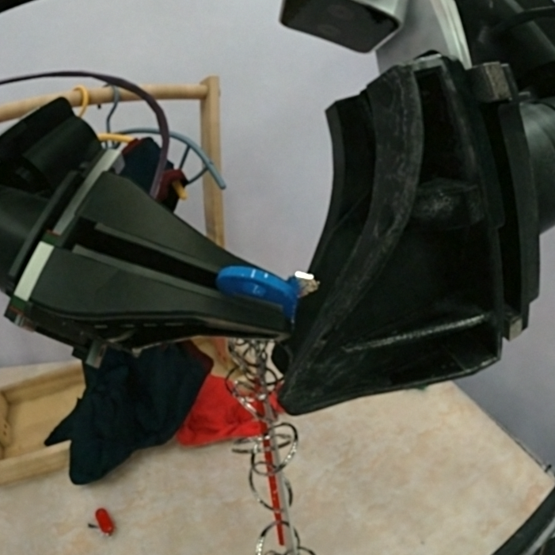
**From the camera's point of view, is the spot at x=128, y=454 more than 0.2 m away?**
Yes

**Would the wooden clothes rack @ x=36, y=398 be farther from the viewpoint than the spot at x=218, y=294?**
Yes

**In terms of depth, which comes first from the camera: the blue key tag @ x=284, y=299 or the blue grey clothes hanger @ x=178, y=137?**
The blue key tag

**Along the camera's optical axis, how much farther is the spot at x=341, y=199 than the spot at x=151, y=298?**
0.03 m

**Which is at a greater distance from the camera, the spot at x=104, y=408 or the spot at x=524, y=123?**
The spot at x=104, y=408

**Say how far the blue key tag @ x=284, y=299 is from the wooden clothes rack @ x=36, y=398.**
0.72 m

**Distance from the blue grey clothes hanger @ x=178, y=137 to the spot at x=524, y=123?**
0.34 m

